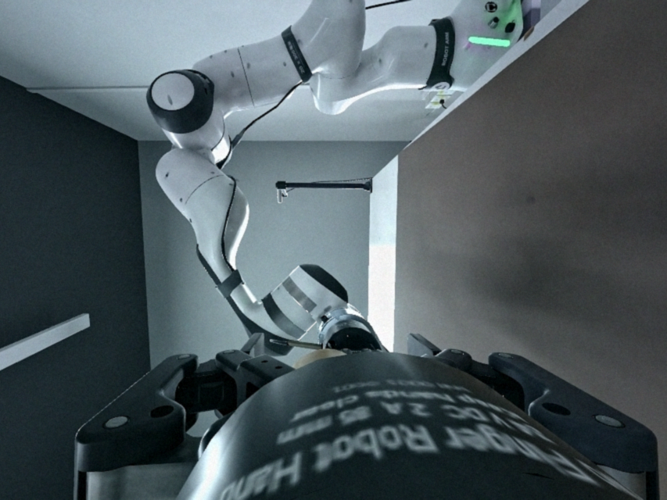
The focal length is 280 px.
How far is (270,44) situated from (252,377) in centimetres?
61.9

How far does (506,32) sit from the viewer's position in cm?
54.6

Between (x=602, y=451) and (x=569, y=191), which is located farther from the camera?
(x=569, y=191)

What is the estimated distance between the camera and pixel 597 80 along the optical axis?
30.5cm

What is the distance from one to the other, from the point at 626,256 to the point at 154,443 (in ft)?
1.252

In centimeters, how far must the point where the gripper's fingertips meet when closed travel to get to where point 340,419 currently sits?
15.5

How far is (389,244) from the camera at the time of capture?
3.598 feet

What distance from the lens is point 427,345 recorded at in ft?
0.471

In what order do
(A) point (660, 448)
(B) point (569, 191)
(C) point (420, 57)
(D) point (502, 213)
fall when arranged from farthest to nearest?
(C) point (420, 57) > (D) point (502, 213) > (B) point (569, 191) > (A) point (660, 448)

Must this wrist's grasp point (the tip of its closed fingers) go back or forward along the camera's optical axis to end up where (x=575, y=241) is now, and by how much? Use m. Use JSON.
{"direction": "forward", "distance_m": 0.148}

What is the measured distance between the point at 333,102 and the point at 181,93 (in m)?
0.332

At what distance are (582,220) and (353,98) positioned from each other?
0.496 metres

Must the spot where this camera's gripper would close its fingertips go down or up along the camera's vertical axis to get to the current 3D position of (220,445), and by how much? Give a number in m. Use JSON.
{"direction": "up", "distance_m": 0.031}

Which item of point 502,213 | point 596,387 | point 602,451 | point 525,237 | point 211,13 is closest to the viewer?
point 602,451

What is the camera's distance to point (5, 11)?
1.003 meters

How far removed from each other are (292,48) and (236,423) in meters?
0.628

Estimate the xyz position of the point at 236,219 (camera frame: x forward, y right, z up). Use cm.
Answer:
(48.7, -17.6, 5.4)

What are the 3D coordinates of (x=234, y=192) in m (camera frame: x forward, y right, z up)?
(0.471, -0.175, 0.099)

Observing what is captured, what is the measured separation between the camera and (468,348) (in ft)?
1.783

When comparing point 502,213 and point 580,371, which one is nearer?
point 580,371

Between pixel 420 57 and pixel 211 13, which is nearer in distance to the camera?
pixel 420 57

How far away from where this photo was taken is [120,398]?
0.259ft

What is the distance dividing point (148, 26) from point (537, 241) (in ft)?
5.193

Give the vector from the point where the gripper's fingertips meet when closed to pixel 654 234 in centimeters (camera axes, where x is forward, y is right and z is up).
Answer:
(7.7, 27.1, 7.3)

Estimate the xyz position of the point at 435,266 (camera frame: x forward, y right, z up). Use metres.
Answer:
(0.686, 0.236, -0.038)

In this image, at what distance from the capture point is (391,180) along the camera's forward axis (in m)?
1.061

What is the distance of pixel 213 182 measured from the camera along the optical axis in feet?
1.557
